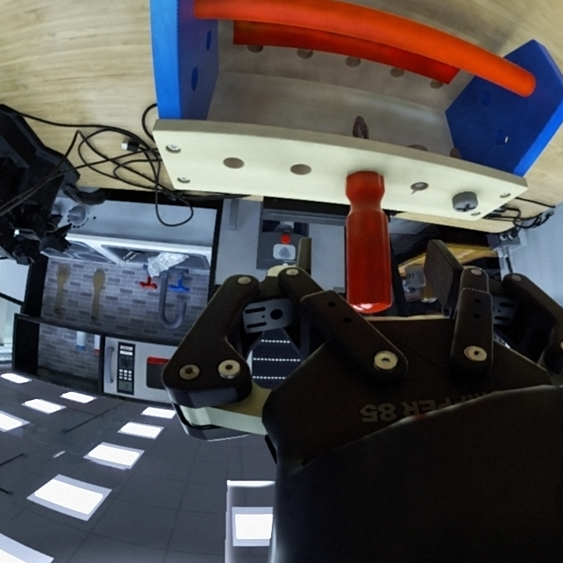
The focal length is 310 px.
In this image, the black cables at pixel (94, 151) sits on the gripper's left.
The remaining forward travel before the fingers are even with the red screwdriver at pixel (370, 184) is 20 millimetres.
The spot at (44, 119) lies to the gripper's left.
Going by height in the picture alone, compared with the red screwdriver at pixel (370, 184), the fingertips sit lower.
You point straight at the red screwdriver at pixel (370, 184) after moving 2 millimetres to the right and 32 millimetres up.
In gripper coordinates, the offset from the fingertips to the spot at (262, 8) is 57 millimetres to the left, 130 millimetres up and 6 millimetres forward.
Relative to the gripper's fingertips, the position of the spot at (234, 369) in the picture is lower.
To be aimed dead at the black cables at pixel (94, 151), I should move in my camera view up.
